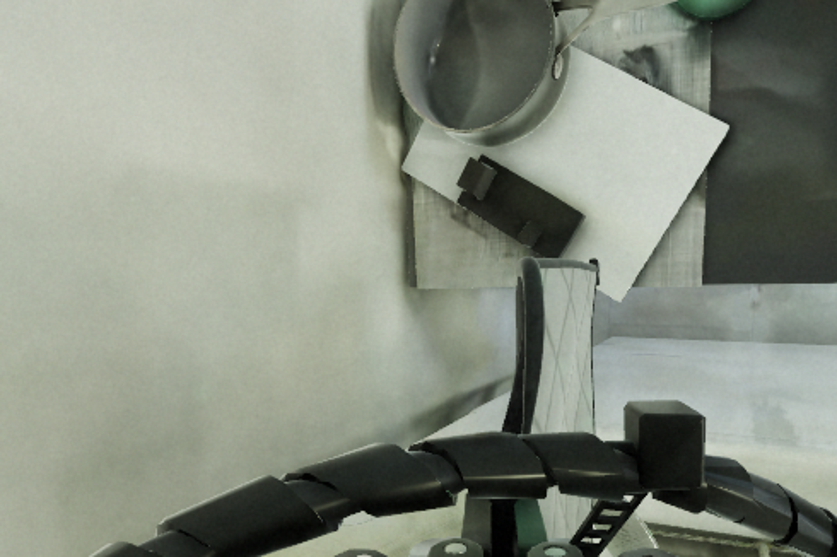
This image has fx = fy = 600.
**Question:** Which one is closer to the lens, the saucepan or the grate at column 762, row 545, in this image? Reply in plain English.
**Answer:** Pretty sure it's the grate.

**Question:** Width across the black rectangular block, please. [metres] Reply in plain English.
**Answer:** Maybe 0.058 meters.

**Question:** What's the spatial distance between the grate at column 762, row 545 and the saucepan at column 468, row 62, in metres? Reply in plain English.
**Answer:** Around 0.558 meters, point to point.

